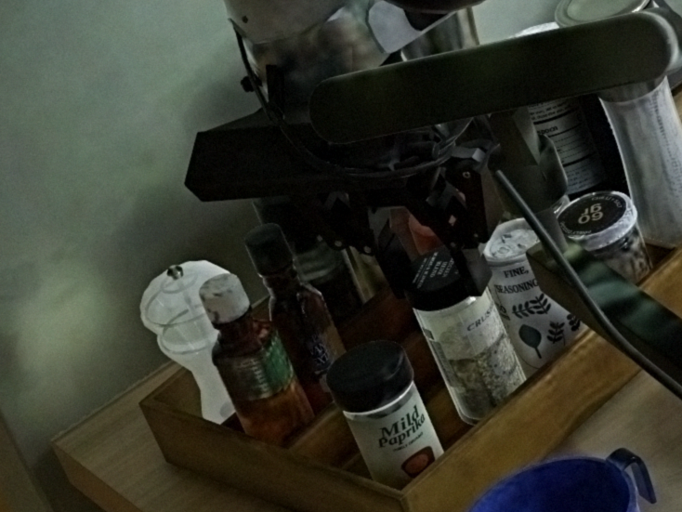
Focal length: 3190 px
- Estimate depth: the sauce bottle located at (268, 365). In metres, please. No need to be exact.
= 2.0
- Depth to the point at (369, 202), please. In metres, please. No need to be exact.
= 1.9
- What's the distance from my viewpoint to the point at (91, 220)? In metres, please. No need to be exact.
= 2.2
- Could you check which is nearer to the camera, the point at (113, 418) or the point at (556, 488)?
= point at (556, 488)
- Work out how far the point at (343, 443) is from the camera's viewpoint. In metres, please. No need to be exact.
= 2.0
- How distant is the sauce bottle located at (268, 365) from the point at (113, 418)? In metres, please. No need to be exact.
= 0.2
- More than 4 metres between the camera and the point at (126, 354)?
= no
